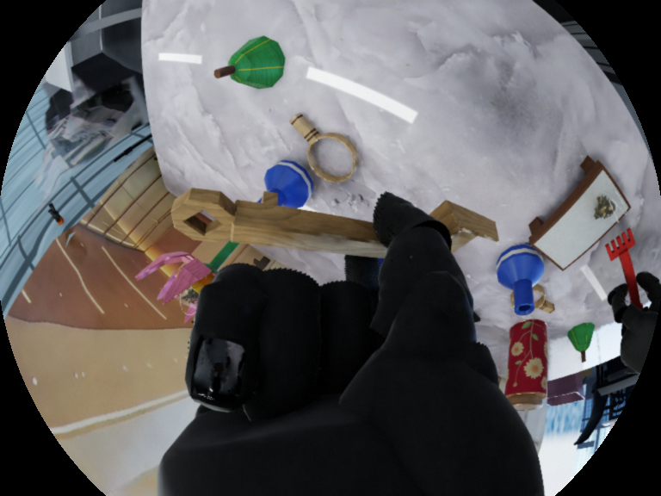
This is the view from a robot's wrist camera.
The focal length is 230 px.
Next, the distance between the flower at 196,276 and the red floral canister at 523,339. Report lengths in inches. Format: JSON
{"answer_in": 23.3}
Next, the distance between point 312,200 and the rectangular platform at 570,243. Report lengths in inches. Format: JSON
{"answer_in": 16.6}
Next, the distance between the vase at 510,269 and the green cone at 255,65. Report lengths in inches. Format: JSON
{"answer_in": 17.7}
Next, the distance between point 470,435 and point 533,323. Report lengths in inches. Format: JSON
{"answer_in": 22.1}
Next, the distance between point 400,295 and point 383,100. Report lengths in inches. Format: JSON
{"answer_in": 10.4}
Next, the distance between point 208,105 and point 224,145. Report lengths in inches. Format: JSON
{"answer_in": 3.5}
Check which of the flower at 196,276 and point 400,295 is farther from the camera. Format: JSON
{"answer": "flower at 196,276"}
